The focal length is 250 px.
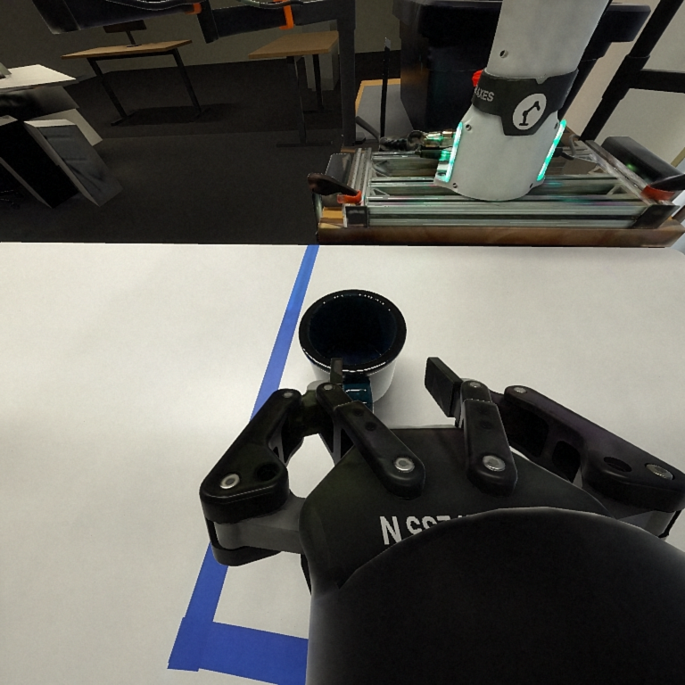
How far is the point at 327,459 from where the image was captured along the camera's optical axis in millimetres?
261

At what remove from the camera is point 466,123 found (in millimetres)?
388

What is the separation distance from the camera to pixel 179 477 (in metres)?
0.26

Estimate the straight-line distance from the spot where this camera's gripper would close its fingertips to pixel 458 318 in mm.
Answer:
236

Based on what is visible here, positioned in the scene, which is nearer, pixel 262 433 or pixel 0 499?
pixel 262 433

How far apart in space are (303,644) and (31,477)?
324 mm

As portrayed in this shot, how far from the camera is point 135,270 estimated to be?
1.537 feet

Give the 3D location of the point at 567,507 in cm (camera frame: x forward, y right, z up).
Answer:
(6.6, 5.9, -4.3)

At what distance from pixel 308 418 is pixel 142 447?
0.28 m

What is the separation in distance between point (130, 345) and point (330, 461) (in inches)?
13.20

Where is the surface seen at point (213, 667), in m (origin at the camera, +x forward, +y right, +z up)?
(0.185, -0.095, -0.239)

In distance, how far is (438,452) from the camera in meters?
0.08

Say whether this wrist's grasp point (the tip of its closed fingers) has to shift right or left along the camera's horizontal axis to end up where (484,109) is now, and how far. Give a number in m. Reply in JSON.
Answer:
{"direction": "right", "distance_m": 0.174}

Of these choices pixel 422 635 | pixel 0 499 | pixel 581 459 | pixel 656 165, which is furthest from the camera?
pixel 656 165

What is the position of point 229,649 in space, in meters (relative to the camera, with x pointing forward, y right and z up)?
(0.189, -0.085, -0.231)

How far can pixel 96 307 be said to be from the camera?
41.7 centimetres

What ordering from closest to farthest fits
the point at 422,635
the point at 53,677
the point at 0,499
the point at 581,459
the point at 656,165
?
the point at 422,635, the point at 581,459, the point at 53,677, the point at 0,499, the point at 656,165

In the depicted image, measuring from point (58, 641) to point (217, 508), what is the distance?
299 millimetres

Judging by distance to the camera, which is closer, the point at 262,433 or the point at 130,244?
the point at 262,433

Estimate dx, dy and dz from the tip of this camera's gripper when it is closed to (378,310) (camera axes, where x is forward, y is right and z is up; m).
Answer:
(0.097, 0.011, 0.052)

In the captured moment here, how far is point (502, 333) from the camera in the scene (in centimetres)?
33.9

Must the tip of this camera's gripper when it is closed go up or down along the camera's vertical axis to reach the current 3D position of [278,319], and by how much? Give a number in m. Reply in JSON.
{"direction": "up", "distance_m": 0.052}

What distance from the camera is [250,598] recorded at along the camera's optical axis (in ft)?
0.67

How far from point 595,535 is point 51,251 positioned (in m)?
0.84

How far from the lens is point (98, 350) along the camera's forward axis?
364 millimetres

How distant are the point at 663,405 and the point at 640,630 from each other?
1.325ft

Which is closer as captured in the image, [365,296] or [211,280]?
[365,296]
